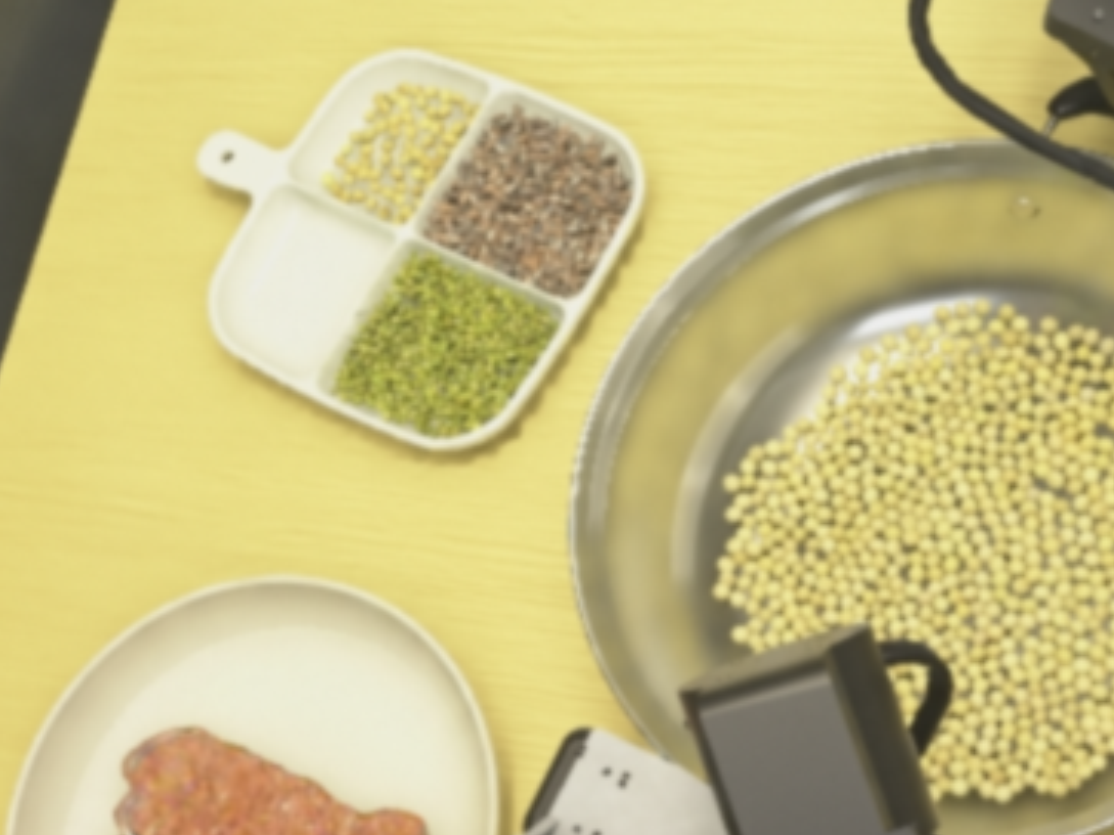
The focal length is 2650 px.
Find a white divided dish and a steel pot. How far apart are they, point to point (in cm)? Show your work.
White divided dish: at (452, 274), depth ≈ 112.1 cm
Steel pot: at (876, 240), depth ≈ 102.2 cm
Difference in the image plane ≈ 16.2 cm
Depth difference = 112.1 − 102.2 = 9.9 cm
Straight-line distance = √(difference in the image plane² + depth difference²) = √(16.2² + 9.9²) = 19.0 cm
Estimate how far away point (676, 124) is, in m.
1.128
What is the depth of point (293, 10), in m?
1.225
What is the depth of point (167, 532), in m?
1.140
